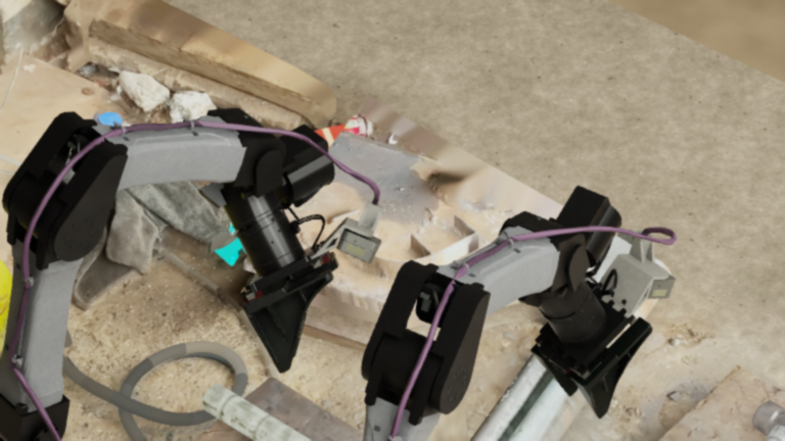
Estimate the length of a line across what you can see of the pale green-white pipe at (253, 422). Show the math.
Actual size ≈ 3.2 cm
Opposite edges: (246, 435), (262, 410)
Size in pixels = √((262 - 246)² + (435 - 410)²) = 30 px
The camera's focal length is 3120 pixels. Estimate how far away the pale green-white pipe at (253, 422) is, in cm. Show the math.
Distance = focal length · actual size / size in pixels = 3120 · 3.2 / 30 = 332.8 cm
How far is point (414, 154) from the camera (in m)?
3.766
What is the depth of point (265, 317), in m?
3.337
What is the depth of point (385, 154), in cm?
376.4
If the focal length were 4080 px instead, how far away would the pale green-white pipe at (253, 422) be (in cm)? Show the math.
Distance = focal length · actual size / size in pixels = 4080 · 3.2 / 30 = 435.2 cm
